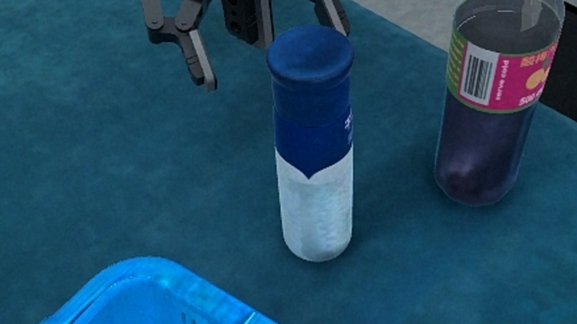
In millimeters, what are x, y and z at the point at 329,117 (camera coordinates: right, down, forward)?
(23, -25, 391)

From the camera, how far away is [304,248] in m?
0.48

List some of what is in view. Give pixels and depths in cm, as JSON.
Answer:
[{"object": "soda bottle", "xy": [492, 128], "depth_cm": 44.9}, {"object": "blue white cylindrical container", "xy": [319, 182], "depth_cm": 42.7}]

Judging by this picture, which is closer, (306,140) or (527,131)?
(306,140)

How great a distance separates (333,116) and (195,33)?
117 mm

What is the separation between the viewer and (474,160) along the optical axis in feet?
1.56

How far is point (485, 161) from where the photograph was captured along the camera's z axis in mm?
473

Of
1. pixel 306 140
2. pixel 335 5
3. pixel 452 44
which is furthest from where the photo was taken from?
pixel 335 5

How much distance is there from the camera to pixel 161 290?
0.37 m

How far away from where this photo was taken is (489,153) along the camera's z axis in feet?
1.53

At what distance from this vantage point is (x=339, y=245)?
19.17 inches

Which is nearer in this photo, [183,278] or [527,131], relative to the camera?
[183,278]

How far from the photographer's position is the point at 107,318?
37.3 cm

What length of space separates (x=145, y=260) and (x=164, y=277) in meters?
0.02

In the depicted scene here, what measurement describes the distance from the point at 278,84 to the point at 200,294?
0.12 metres

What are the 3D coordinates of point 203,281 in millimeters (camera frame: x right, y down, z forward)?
(-46, 64, 368)

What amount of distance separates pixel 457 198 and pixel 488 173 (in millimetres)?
38

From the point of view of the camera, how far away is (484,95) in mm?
430
